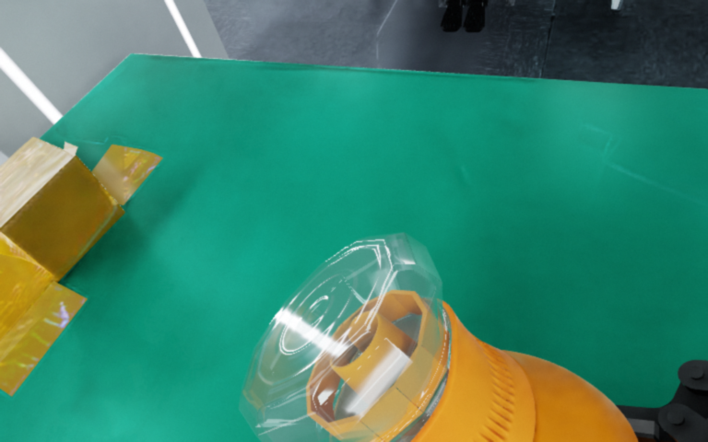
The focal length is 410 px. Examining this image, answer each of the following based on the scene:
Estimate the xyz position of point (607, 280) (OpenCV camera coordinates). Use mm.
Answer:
(269, 63, 439)

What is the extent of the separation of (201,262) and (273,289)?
11.3 centimetres

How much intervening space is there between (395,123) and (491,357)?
0.559 meters

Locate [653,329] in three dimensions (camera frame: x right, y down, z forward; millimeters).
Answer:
(292, 106, 403)

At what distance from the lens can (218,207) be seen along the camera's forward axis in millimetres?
592

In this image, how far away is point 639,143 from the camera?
541 mm

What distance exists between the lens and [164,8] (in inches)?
40.39

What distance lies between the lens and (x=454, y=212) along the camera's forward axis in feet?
1.712

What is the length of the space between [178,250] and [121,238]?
0.324ft

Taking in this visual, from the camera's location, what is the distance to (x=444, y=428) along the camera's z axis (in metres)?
0.093

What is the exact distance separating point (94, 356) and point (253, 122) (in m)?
0.414

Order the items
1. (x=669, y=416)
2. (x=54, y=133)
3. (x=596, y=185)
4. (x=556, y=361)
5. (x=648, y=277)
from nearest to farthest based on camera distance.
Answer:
(x=669, y=416) → (x=556, y=361) → (x=648, y=277) → (x=596, y=185) → (x=54, y=133)

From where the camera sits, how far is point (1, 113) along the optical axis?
74.6cm

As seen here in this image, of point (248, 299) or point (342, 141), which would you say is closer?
point (248, 299)

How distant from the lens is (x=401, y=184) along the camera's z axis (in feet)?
1.848

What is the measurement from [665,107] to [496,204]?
29.1 centimetres

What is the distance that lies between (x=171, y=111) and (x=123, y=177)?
0.161 metres

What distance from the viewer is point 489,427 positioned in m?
0.098

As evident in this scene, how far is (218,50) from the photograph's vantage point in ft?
4.040

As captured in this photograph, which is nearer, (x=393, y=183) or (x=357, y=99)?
(x=393, y=183)

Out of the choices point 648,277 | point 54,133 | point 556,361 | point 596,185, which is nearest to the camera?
point 556,361

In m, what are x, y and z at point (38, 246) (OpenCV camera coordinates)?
(-0.395, 0.032, 0.515)
